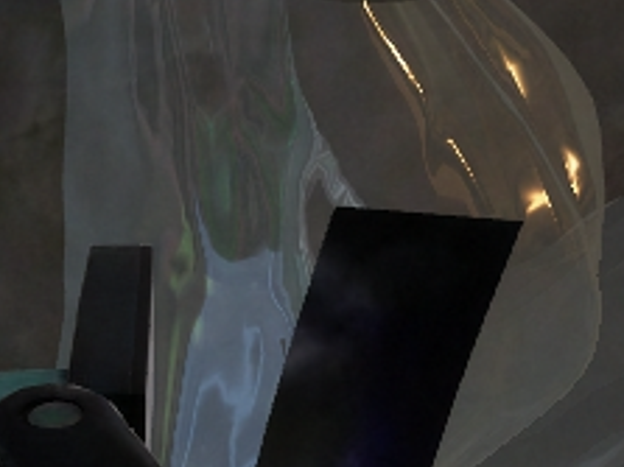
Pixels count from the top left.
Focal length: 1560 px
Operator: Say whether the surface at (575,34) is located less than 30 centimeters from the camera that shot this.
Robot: yep
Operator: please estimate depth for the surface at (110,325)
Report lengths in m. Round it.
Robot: about 0.15 meters
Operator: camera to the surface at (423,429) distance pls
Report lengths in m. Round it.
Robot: about 0.15 meters
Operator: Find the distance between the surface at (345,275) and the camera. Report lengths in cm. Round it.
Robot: about 15 centimeters
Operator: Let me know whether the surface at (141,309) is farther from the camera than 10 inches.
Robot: nope
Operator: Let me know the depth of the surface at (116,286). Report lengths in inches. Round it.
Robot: about 6 inches
